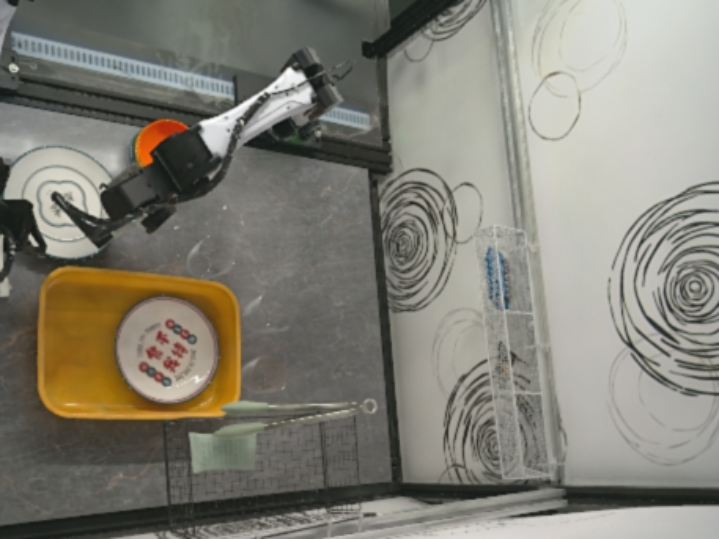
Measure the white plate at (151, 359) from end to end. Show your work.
Physical size ~ 19.9 cm
Opposite edges: (167, 295), (167, 405)
Size in pixels = 405 - 295 = 110 px
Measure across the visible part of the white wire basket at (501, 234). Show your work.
Physical size ~ 46.2 cm
Opposite edges: (504, 226), (534, 477)
Size in pixels = sqrt((534 - 504)**2 + (477 - 226)**2) = 253 px
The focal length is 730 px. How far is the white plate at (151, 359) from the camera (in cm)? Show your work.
Distance = focal length * physical size / size in pixels = 730 * 19.9 / 110 = 132.1 cm
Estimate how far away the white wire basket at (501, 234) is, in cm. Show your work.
Distance = focal length * physical size / size in pixels = 730 * 46.2 / 253 = 133.3 cm
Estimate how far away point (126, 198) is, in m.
1.035
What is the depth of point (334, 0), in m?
1.678
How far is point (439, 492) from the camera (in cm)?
153.4
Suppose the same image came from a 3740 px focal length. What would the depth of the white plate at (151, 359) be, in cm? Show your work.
Distance = focal length * physical size / size in pixels = 3740 * 19.9 / 110 = 676.6 cm
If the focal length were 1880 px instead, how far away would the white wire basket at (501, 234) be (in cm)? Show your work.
Distance = focal length * physical size / size in pixels = 1880 * 46.2 / 253 = 343.3 cm
